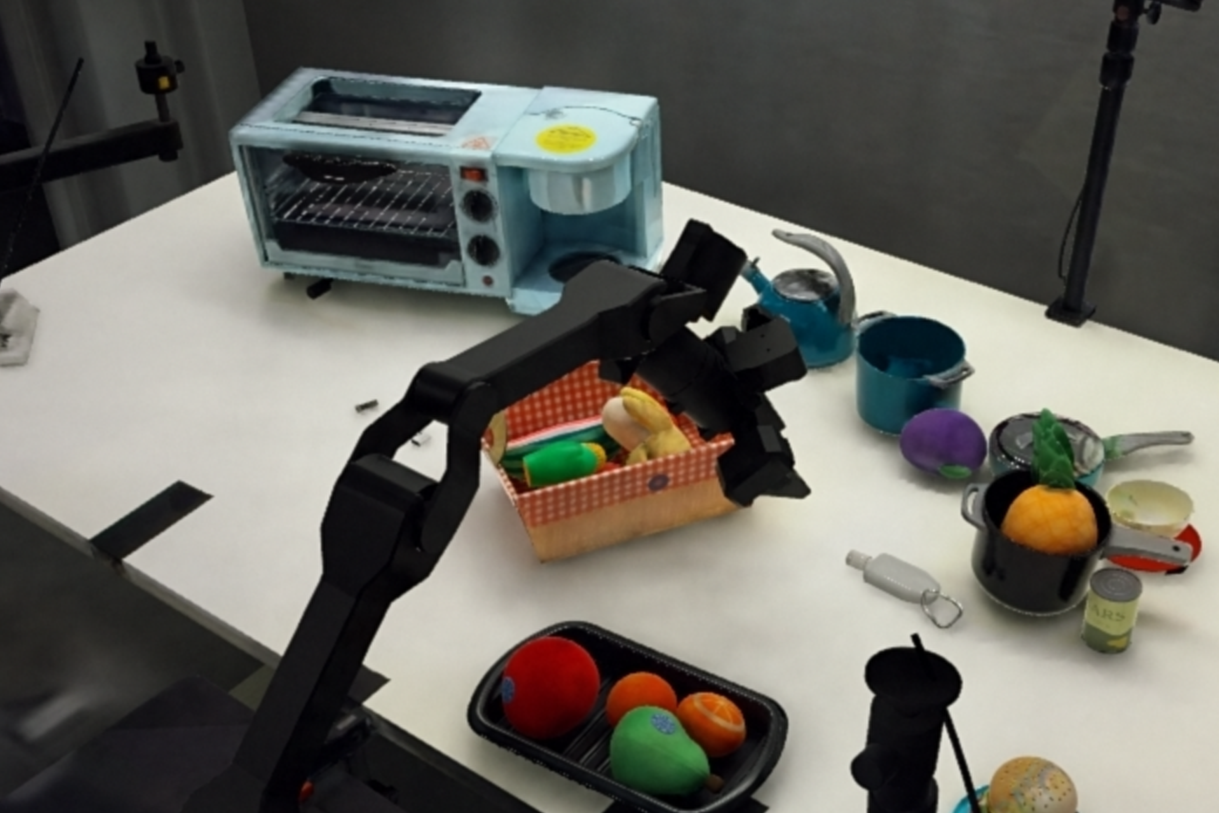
In reality, the large red plush at (544, 696) is 0.3 feet wide.
Comparing how far the black pot at (994, 566) and the light blue toaster oven at (537, 184) are from the camera, the nearer is the black pot.
